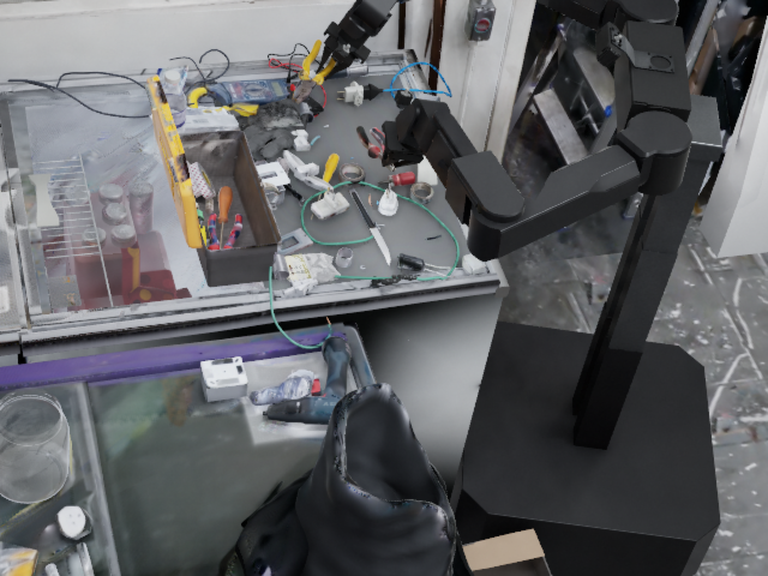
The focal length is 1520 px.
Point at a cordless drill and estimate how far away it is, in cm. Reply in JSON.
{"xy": [336, 370], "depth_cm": 282.5}
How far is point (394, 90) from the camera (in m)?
3.389
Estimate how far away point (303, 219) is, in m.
3.083
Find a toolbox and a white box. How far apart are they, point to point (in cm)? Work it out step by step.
Toolbox: pixel (255, 258), depth ≈ 287.3 cm
White box: pixel (220, 382), depth ≈ 277.7 cm
Offset across the image ≈ 23.4 cm
Depth offset = 287.3 - 277.7 = 9.6 cm
Straight-line distance = √(offset across the image² + depth offset²) = √(23.4² + 9.6²) = 25.3 cm
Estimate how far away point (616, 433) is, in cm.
366.3
